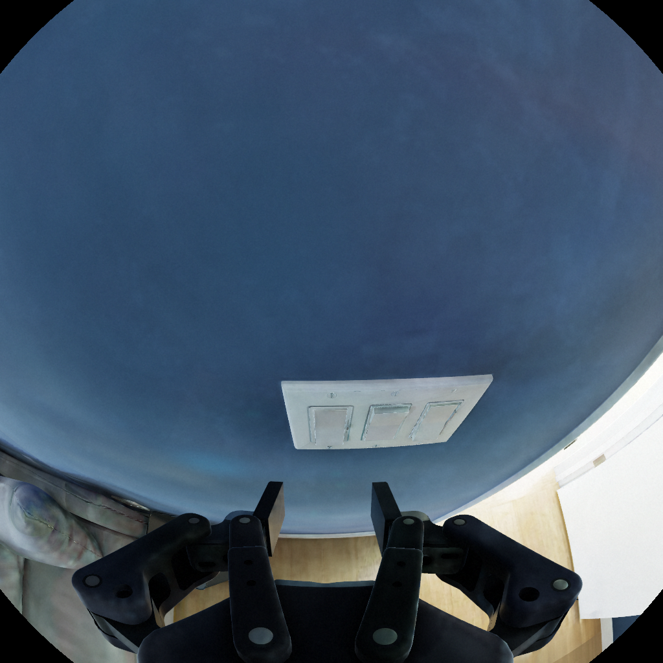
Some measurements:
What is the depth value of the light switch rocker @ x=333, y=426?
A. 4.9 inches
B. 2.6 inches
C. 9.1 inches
C. 9.1 inches
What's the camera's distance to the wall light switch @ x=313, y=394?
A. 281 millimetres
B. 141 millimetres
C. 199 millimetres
C. 199 millimetres
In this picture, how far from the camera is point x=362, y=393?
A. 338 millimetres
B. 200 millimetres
B. 200 millimetres
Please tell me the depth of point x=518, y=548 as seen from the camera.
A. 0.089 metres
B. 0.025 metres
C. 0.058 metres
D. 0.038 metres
C. 0.058 metres
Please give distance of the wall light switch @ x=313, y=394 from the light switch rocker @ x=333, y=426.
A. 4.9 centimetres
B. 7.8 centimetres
A. 4.9 centimetres
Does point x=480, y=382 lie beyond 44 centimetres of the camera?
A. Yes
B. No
B. No
